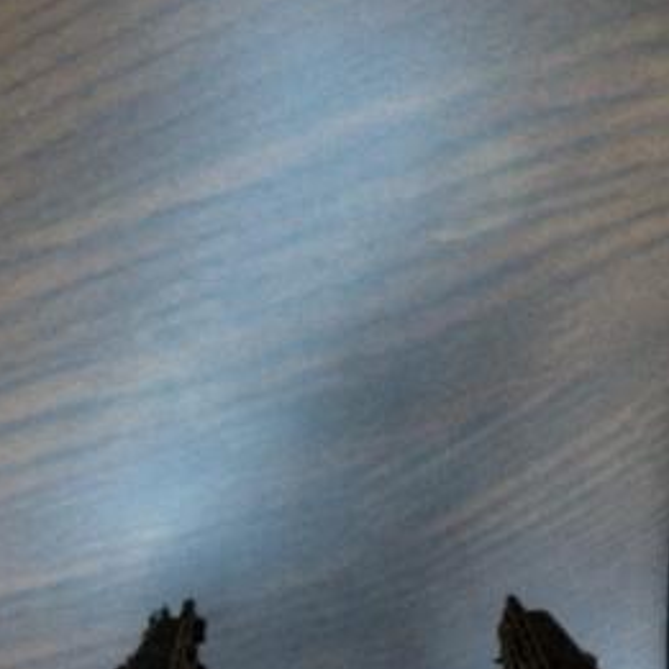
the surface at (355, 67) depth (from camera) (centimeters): 18.9
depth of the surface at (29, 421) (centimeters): 18.3
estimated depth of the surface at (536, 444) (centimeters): 18.9
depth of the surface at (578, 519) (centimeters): 19.0
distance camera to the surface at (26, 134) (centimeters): 18.5
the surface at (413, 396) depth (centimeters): 18.8
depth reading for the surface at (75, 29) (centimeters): 18.6
